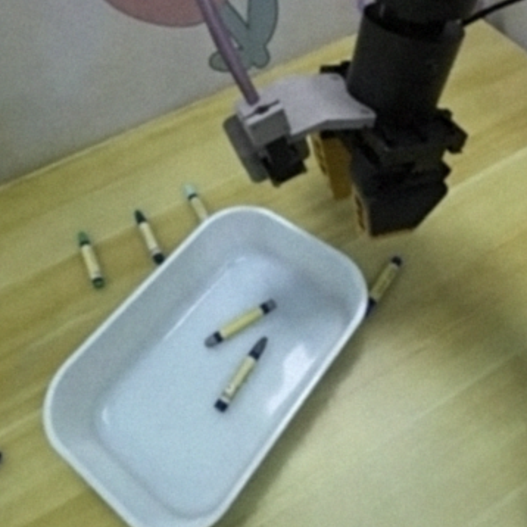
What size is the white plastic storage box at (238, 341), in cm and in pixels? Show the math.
Real size ≈ 24.7 cm
Edge pixels: (94, 489), (331, 246)
Apparent size = √((331 - 94)² + (489 - 246)²) = 339 px
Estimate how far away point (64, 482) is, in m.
0.359
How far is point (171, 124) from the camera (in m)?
0.553
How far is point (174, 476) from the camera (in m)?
0.354
